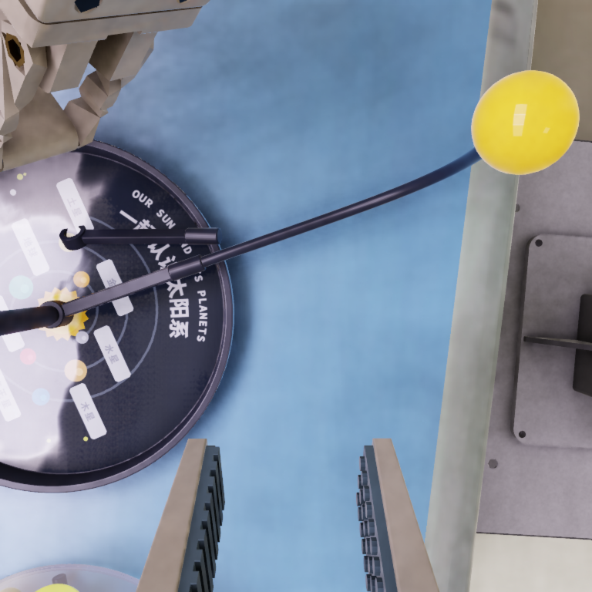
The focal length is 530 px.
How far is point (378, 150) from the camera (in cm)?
20.3
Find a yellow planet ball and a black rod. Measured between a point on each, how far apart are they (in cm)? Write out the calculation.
Yellow planet ball: at (519, 108), depth ≈ 10.2 cm
Black rod: at (173, 271), depth ≈ 18.0 cm
Offset in the image plane ≈ 8.9 cm
Depth offset = 18.0 - 10.2 = 7.8 cm
Total distance = √(offset in the image plane² + depth offset²) = √(8.9² + 7.8²) = 11.8 cm
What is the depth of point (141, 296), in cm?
19.7
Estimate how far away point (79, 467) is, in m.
0.198
